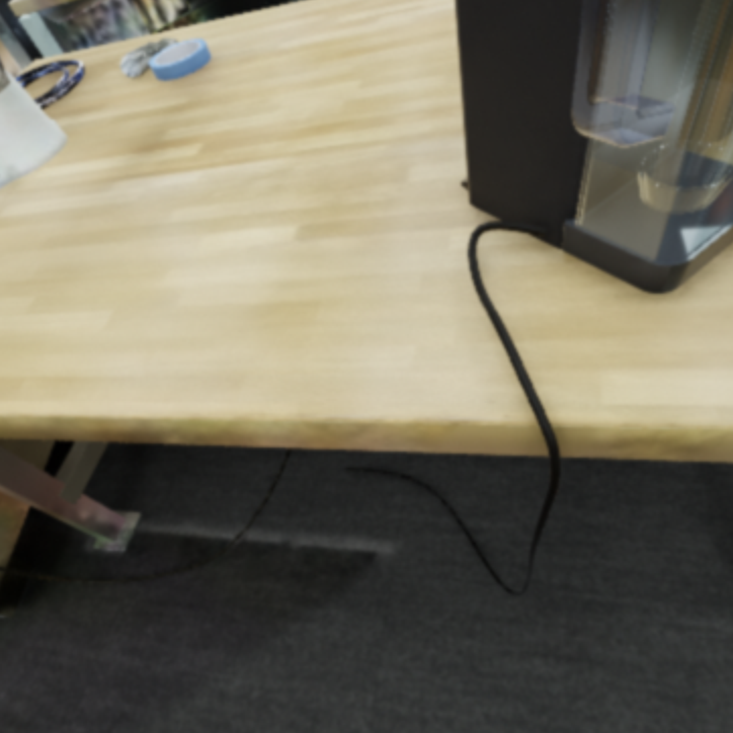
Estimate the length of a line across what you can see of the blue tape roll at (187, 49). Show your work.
Actual span ≈ 9.6 cm
Opposite edges: (154, 73), (207, 46)
Span in pixels = sqrt((207 - 154)^2 + (73 - 46)^2) = 59 px
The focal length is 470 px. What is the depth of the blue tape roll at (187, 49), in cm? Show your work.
Distance from the camera = focal length * actual span / span in pixels = 470 * 9.6 / 59 = 76.5 cm
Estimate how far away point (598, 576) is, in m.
0.894
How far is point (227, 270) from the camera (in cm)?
45.2
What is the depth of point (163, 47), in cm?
84.0
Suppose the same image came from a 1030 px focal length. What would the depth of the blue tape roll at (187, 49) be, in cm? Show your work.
Distance from the camera = focal length * actual span / span in pixels = 1030 * 9.6 / 59 = 167.6 cm
